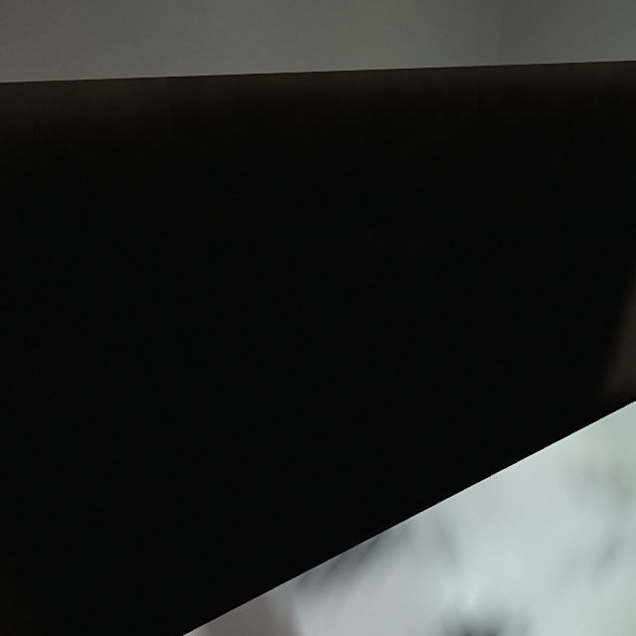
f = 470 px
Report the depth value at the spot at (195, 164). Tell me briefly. From the viewpoint of this photo, the spot at (195, 164) is 1.4 m away.
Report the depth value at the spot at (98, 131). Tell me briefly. From the viewpoint of this photo, the spot at (98, 131) is 1.3 m away.
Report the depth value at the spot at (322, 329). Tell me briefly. From the viewpoint of this photo, the spot at (322, 329) is 1.9 m away.
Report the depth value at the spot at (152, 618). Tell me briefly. From the viewpoint of this photo, the spot at (152, 618) is 2.1 m away.
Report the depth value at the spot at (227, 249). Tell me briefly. From the viewpoint of this photo, the spot at (227, 249) is 1.6 m away.
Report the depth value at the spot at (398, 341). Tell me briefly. From the viewpoint of this photo, the spot at (398, 341) is 2.1 m away.
